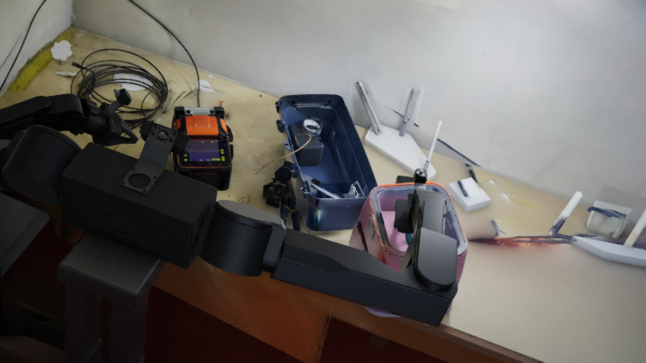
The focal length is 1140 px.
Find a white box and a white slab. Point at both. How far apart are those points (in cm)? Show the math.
White box: at (466, 192), depth ~ 292.8 cm
White slab: at (401, 148), depth ~ 302.7 cm
Difference across the image ~ 19.7 cm
Depth difference = 302.7 - 292.8 = 9.9 cm
Straight-line distance = sqrt(difference across the image**2 + depth difference**2) = sqrt(19.7**2 + 9.9**2) = 22.0 cm
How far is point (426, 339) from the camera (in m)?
2.642
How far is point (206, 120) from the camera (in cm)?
282.3
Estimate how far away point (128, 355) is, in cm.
214.1
